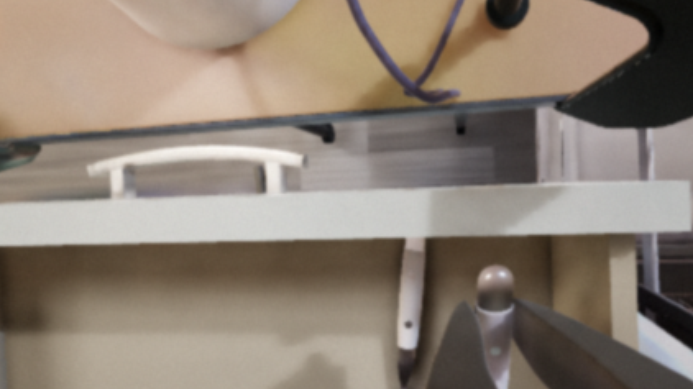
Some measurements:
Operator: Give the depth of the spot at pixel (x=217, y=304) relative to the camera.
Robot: 291 millimeters
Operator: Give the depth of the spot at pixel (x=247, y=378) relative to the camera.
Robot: 286 millimeters
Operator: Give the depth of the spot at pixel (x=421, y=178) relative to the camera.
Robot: 943 millimeters
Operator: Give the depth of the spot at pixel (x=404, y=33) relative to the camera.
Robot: 192 millimeters
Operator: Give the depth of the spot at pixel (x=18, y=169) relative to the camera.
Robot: 1319 millimeters
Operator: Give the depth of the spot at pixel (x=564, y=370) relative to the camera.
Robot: 96 millimeters
